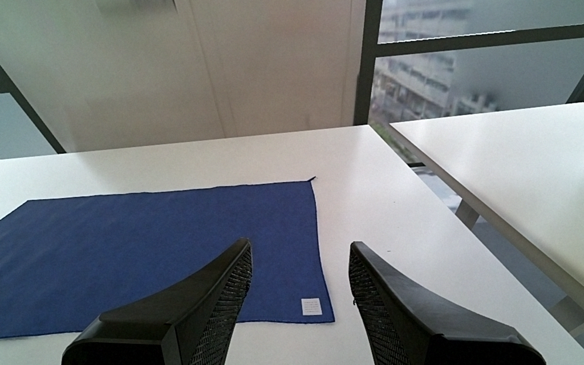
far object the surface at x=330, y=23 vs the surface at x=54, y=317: The surface at x=330, y=23
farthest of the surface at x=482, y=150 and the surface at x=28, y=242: The surface at x=482, y=150
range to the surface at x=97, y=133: 1032 millimeters
